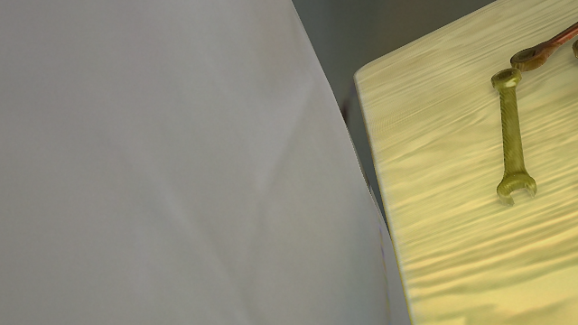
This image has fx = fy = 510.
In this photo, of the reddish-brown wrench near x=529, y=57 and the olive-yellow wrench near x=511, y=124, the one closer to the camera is the olive-yellow wrench.
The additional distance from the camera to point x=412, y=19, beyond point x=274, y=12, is 0.280m.
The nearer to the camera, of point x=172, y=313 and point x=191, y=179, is point x=172, y=313.
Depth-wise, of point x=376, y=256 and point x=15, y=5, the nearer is point x=15, y=5.
